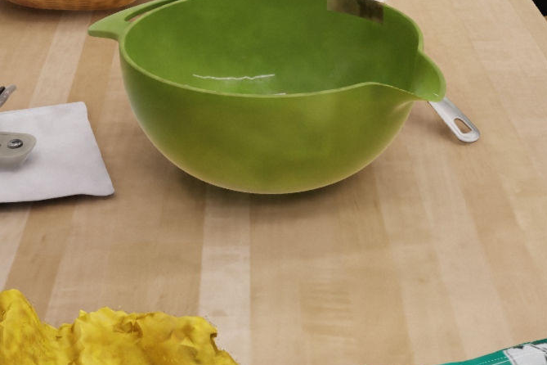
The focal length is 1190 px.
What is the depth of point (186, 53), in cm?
80.5
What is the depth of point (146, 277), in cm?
64.3
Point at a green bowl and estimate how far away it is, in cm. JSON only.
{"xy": [269, 92], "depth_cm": 82.3}
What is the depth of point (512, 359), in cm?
49.7
